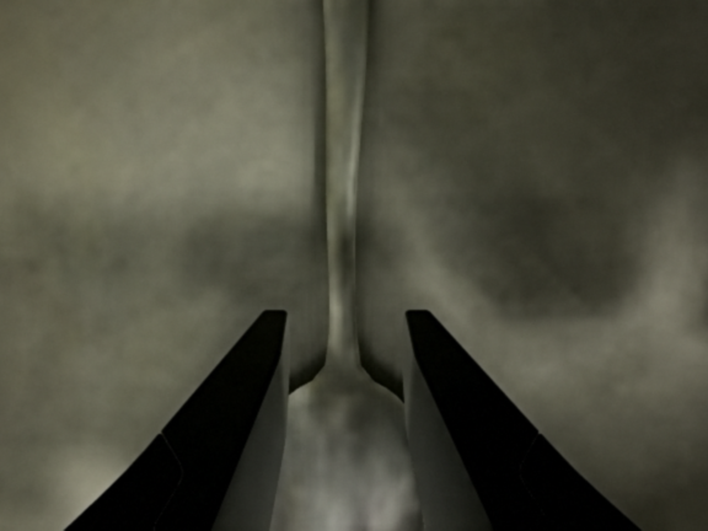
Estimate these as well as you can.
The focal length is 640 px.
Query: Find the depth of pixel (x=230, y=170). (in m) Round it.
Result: 0.13
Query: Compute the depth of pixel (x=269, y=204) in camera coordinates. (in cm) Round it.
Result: 13
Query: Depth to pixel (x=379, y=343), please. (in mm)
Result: 135
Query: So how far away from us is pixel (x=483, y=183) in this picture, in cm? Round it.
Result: 13
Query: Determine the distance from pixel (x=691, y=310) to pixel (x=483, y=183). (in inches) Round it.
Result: 2
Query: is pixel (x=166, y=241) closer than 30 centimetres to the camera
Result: Yep.
